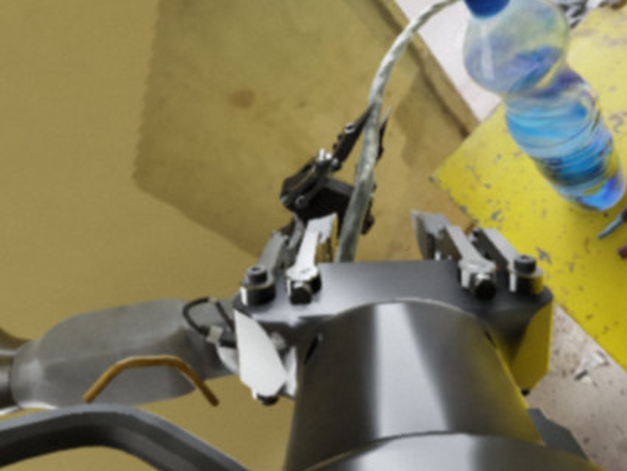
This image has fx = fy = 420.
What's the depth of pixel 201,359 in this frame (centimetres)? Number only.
49.7

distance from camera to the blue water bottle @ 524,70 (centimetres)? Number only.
26.6

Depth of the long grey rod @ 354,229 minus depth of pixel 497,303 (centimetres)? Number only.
17.5

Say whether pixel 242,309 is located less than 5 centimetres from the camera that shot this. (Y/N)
N

